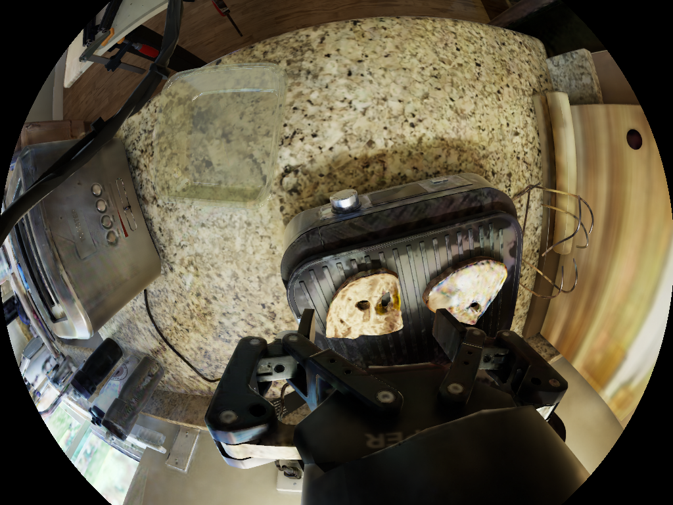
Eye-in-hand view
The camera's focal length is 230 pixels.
Less than 20cm from the camera: is that where the translucent container at (238, 157) is? -> no
What is the Euclidean distance between the dark grey bottle at (127, 406) and the translucent container at (238, 157)? -> 56.2cm
The point at (275, 233) vs the point at (323, 323): how much deeper into the scene is the first? -> 5.0cm
Given the point at (452, 351) and the dark grey bottle at (127, 406), return the one closer to the camera. -> the point at (452, 351)
Estimate how far from the lens the point at (458, 472) is. -> 2.1cm
Tell me how far into the scene the point at (418, 179) sits, measured from the camera. -> 28.2cm
Tell me the distance from the viewpoint to the point at (455, 380). -> 6.8cm
Give me the direct distance from the point at (275, 233) to the point at (458, 472). -> 31.0cm
